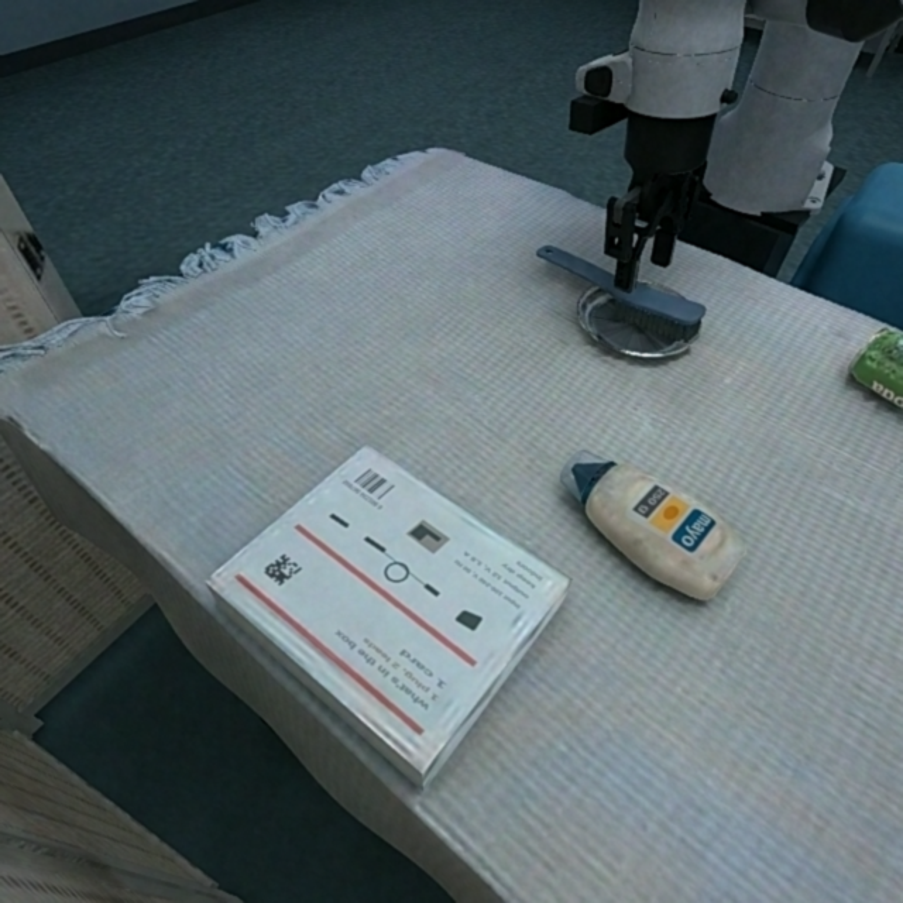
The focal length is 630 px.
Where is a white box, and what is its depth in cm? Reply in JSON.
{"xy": [376, 563], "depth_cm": 45.3}
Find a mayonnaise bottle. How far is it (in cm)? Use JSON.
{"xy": [666, 538], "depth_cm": 47.6}
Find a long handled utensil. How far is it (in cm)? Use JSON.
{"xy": [649, 308], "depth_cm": 66.5}
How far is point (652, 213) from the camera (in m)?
0.59
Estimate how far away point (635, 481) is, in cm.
50.8
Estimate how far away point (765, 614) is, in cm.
48.3
